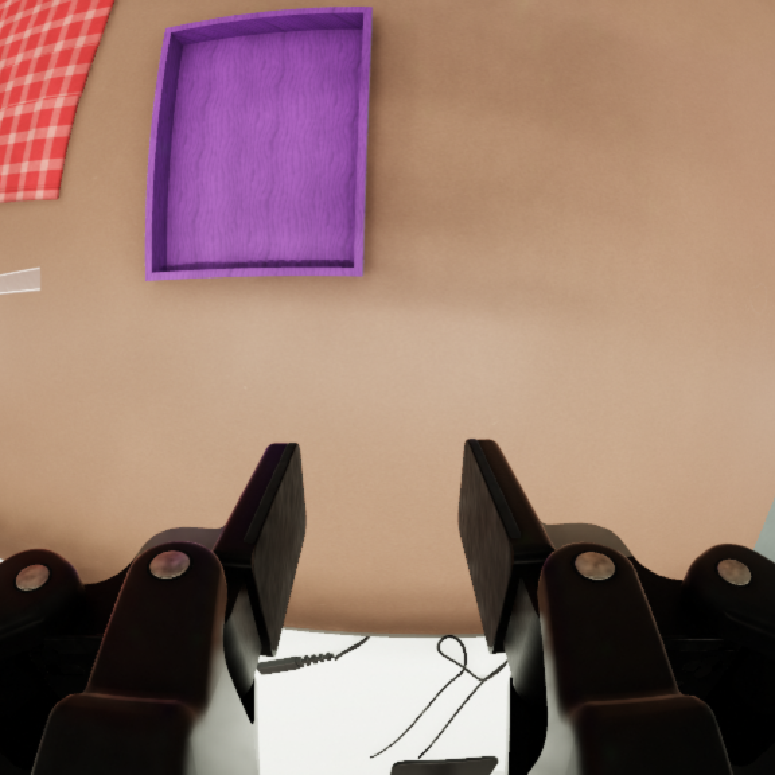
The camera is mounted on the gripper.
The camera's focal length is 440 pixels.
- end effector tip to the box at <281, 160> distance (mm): 401
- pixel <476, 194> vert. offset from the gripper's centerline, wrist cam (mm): 109 up
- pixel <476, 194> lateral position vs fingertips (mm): 96 right
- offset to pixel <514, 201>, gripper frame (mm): 136 right, 104 up and 367 forward
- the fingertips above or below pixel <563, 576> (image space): above
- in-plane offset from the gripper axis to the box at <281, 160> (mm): 100 left and 144 up
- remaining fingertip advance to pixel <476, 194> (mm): 366
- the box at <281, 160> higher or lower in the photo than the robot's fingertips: higher
